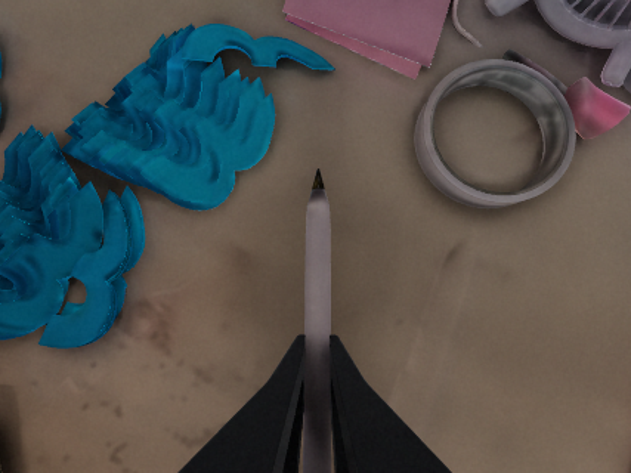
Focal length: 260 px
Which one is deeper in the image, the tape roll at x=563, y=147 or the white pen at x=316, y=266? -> tape roll
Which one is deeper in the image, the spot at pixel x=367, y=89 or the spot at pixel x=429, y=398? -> spot at pixel x=367, y=89
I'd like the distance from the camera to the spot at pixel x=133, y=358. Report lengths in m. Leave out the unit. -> 0.161
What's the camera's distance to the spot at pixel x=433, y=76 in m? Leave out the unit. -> 0.183
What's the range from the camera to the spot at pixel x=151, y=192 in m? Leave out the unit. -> 0.175
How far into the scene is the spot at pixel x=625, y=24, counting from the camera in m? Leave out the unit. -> 0.159
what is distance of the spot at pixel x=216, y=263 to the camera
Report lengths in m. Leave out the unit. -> 0.168
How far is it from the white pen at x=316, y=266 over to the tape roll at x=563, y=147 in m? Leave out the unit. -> 0.172
